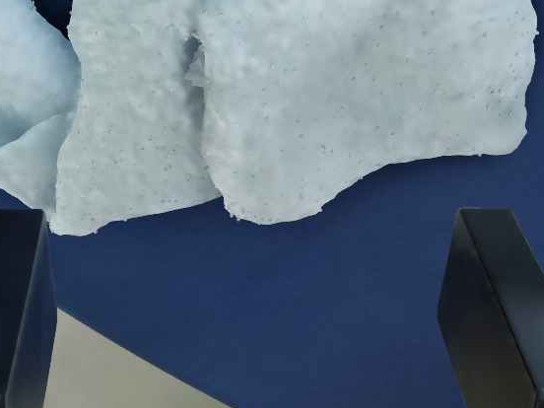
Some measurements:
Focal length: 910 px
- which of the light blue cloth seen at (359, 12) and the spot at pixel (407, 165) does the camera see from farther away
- the spot at pixel (407, 165)
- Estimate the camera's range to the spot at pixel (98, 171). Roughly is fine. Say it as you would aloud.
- eight inches
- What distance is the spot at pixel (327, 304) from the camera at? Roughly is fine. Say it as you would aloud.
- twelve inches
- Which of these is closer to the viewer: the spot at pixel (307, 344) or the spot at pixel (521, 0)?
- the spot at pixel (521, 0)
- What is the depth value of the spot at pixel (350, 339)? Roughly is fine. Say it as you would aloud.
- thirteen inches
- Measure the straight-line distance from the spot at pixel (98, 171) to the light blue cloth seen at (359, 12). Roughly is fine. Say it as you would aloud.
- three inches
